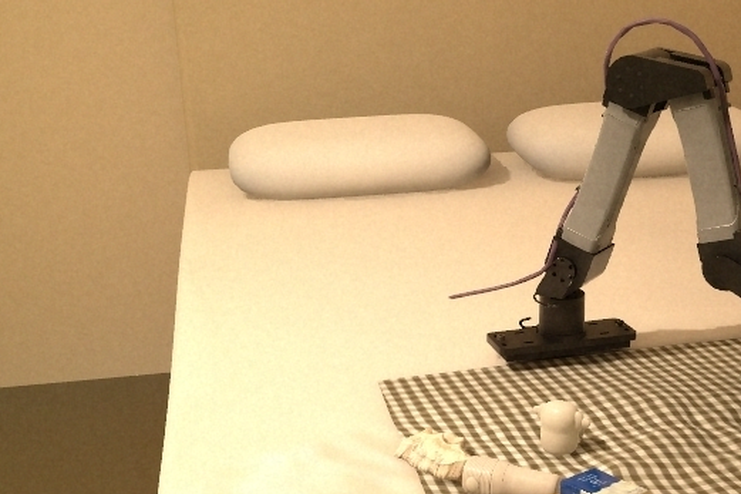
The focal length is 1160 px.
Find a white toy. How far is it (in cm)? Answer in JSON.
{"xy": [561, 424], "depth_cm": 131.7}
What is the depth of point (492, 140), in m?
2.997
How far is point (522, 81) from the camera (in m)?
2.954
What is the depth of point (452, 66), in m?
2.912
